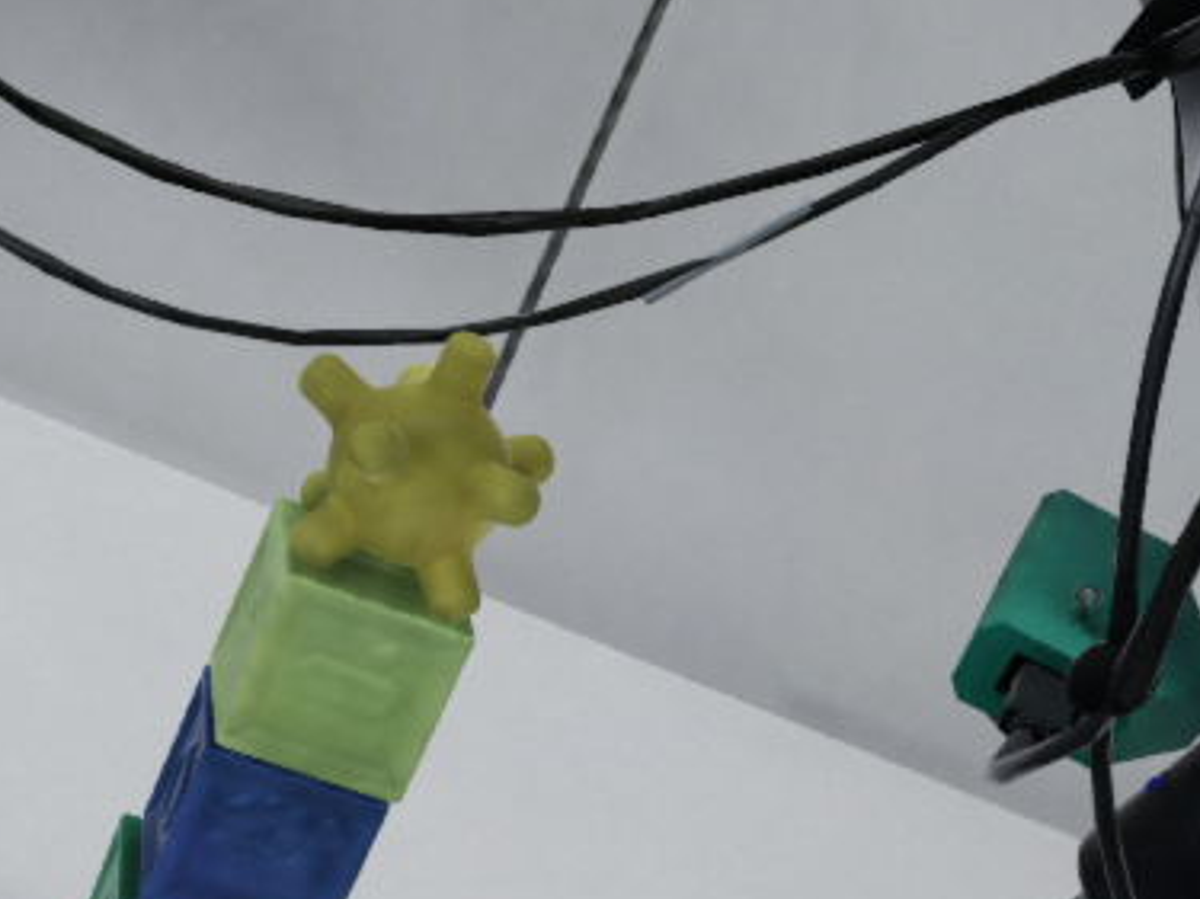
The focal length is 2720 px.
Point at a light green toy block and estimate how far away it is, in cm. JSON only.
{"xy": [337, 670], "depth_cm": 71.5}
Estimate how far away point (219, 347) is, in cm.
132.3
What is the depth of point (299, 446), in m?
1.340
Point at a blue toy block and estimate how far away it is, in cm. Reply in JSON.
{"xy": [251, 862], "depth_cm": 74.0}
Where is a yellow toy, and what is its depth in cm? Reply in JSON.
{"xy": [430, 433], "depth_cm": 69.7}
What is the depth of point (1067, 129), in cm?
124.5
